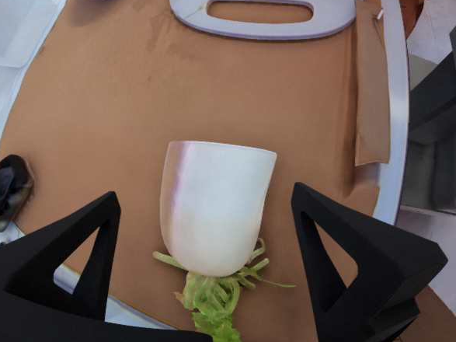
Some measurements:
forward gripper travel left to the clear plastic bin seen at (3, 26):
18 centimeters
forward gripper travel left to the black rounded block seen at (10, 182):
6 centimeters
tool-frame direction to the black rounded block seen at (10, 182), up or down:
down
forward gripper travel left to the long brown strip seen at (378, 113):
4 centimeters
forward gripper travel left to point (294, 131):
6 centimeters
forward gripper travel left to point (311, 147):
5 centimeters
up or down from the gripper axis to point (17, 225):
down
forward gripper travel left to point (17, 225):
5 centimeters
